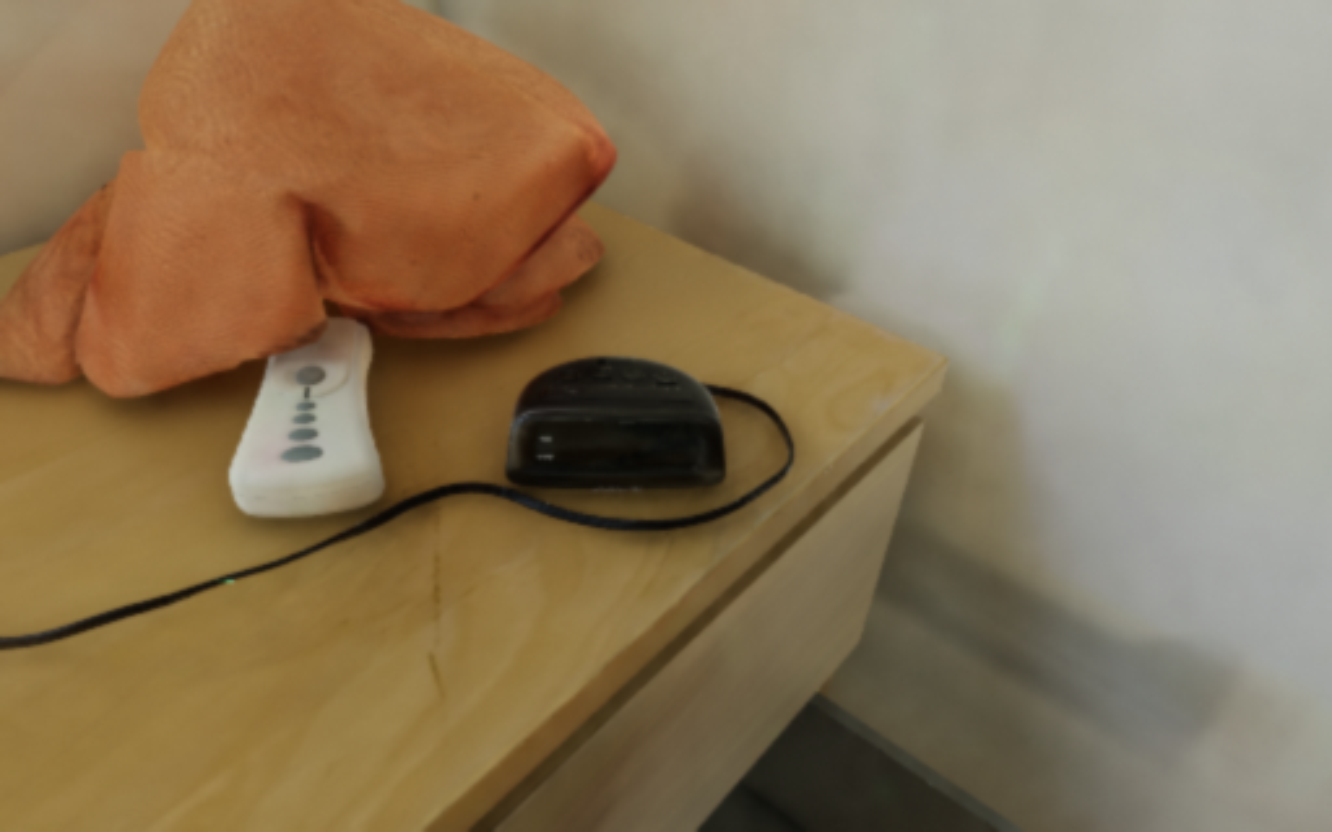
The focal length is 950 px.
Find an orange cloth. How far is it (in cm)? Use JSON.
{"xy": [355, 146], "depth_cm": 42.6}
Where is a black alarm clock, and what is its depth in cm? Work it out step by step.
Pixel: (589, 419)
Edges: (509, 423), (720, 423)
Size in pixels = 720 - 509 = 211 px
Actual size ~ 9.4 cm
Depth = focal length * actual size / size in pixels = 950 * 9.4 / 211 = 42.3 cm
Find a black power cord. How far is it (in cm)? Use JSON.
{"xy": [576, 518], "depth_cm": 42.5}
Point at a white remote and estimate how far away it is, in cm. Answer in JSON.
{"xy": [297, 406], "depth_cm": 42.6}
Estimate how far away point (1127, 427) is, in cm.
57.1
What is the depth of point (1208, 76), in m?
0.463
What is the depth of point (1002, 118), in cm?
53.7
